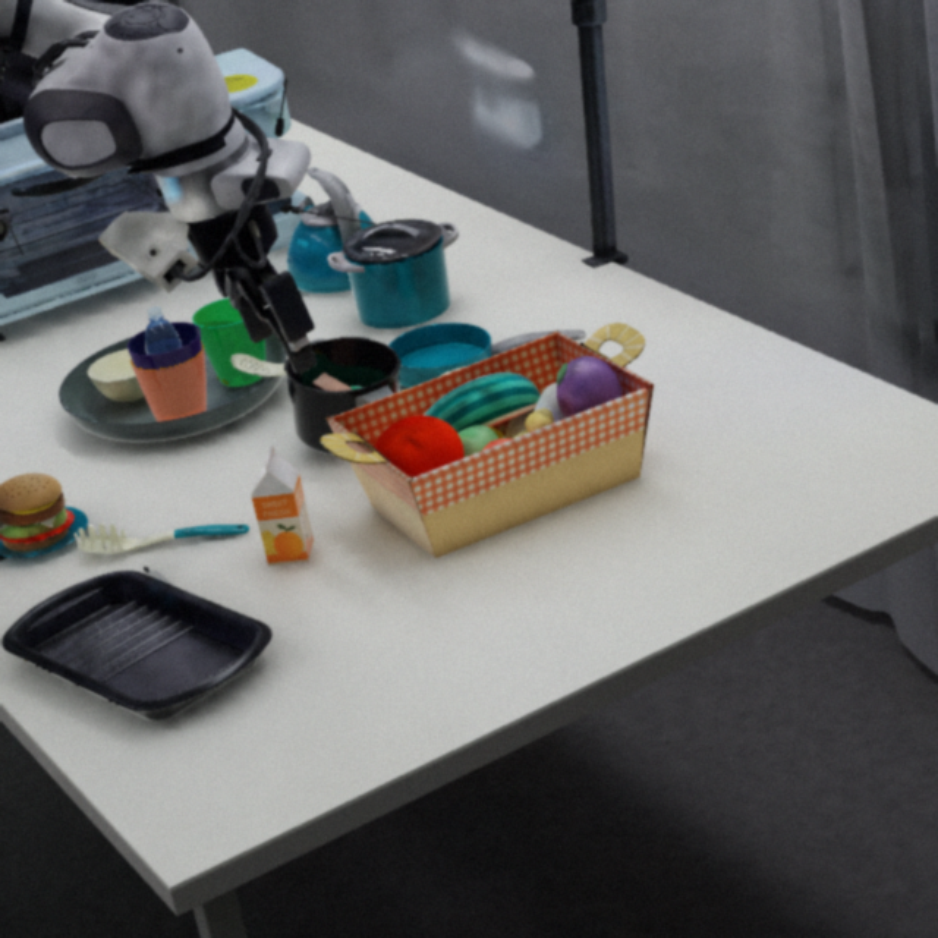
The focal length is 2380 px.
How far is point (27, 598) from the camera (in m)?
2.24
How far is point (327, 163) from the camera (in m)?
3.18
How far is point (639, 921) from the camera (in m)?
2.91
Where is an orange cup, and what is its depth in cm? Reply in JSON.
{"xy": [163, 397], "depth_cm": 246.8}
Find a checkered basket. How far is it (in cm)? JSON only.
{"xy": [547, 460], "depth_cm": 218.4}
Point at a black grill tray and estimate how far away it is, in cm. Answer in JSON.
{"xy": [103, 639], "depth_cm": 213.7}
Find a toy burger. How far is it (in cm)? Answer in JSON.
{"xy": [35, 526], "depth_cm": 230.0}
